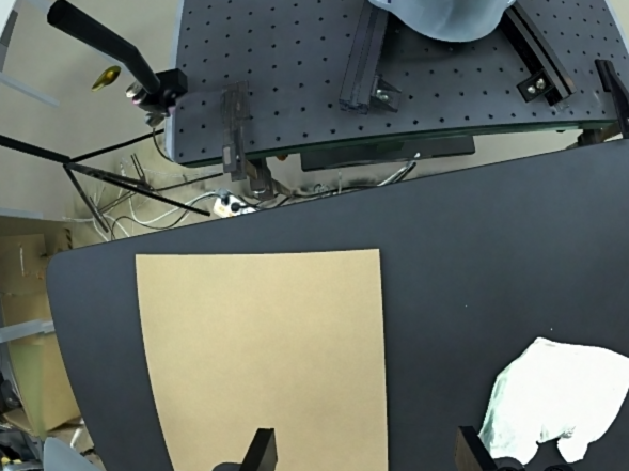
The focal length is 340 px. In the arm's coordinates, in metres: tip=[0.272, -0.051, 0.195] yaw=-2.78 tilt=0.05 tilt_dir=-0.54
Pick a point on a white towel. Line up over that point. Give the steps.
White towel: at (555, 401)
Spot straight below the gripper: (363, 329)
Error right in the image ≈ 0.231 m
Error up in the image ≈ -0.107 m
Image right, in the arm's axes = (cos(yaw), sin(yaw)) = (cos(-2.78), sin(-2.78)) = (-0.935, -0.354)
Image up, in the arm's axes = (-sin(yaw), cos(yaw)) = (0.354, -0.935)
Move = error right × image right + error up × image up = 0.231 × (-0.935, -0.354) + (-0.107) × (0.354, -0.935) = (-0.254, 0.018) m
Target = tip + move = (0.272, -0.051) + (-0.254, 0.018) = (0.018, -0.033) m
Distance to move = √((-0.254)² + 0.018²) = 0.255 m
Lined up before moving (within 0.02 m)? 0.255 ≥ 0.02, so no
